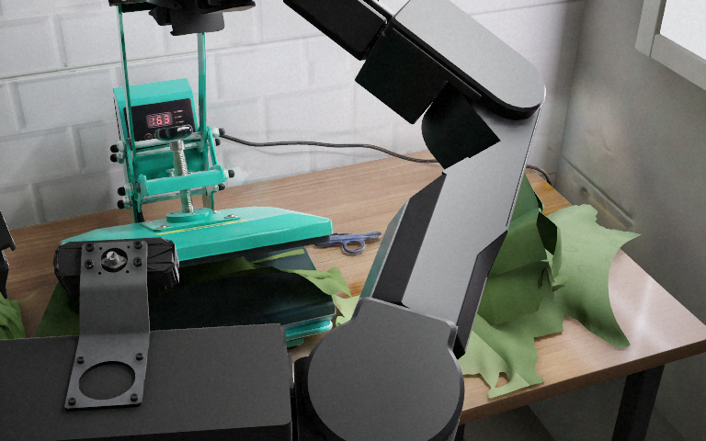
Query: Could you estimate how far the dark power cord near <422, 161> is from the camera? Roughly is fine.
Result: 1.6 meters
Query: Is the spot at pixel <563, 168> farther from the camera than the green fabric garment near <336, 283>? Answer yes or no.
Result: yes
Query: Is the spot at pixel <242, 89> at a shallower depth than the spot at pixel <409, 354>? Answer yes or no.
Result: no
